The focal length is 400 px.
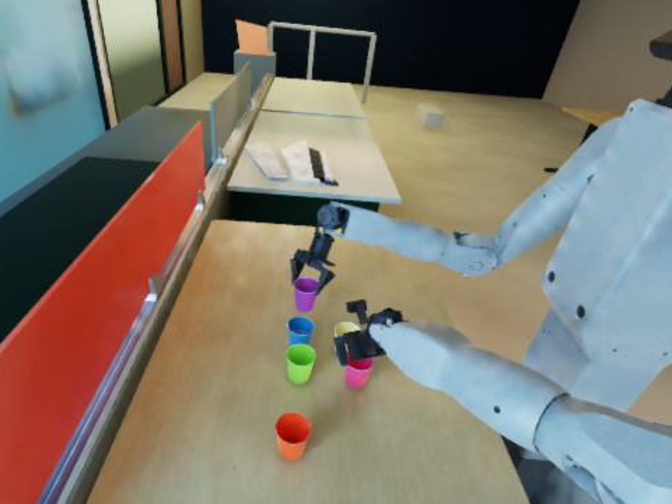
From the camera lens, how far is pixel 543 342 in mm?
1070

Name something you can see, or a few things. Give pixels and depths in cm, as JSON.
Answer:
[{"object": "red-orange plastic cup", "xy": [289, 424], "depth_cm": 89.0}, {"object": "purple plastic cup", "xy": [305, 287], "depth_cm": 118.8}, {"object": "green plastic cup", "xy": [297, 370], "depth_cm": 100.0}]

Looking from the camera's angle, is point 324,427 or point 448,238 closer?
point 324,427

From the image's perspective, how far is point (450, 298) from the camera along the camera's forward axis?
8.865 feet

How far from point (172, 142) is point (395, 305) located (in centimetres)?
182.5

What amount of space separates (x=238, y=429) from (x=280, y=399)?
12.8 cm

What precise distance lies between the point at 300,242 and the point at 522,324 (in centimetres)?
167.6

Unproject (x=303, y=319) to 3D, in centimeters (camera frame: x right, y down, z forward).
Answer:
(-9.9, 19.6, 114.3)

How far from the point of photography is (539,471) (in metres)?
1.197

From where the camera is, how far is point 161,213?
47.44 inches

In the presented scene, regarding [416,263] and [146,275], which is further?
[416,263]

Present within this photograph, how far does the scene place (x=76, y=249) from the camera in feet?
4.320

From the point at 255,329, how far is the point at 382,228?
482 millimetres

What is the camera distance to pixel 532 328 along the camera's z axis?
2.562 metres

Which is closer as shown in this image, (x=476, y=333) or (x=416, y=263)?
(x=416, y=263)

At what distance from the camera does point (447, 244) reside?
114.3cm

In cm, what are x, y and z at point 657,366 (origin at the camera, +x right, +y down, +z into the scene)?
(67.5, 24.2, 91.7)

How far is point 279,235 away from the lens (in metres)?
1.657
